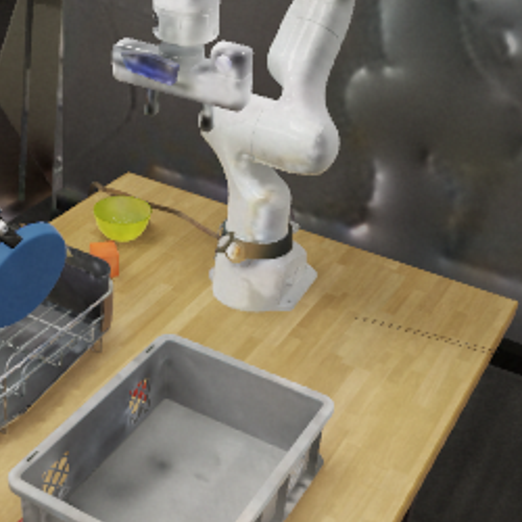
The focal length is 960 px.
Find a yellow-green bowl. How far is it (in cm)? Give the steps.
Pixel: (130, 218)
Edges: (96, 219), (150, 219)
Apparent span = 150 - 96 = 54 px
Real span ≈ 11.2 cm
Depth = focal length × real span / apparent span = 960 × 11.2 / 54 = 199.1 cm
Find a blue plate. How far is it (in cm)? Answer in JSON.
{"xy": [7, 289], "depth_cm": 141.0}
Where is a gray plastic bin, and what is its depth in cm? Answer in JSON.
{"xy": [209, 510], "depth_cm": 134.4}
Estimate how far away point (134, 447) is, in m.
1.45
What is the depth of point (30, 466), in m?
1.24
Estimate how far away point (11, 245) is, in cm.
136.3
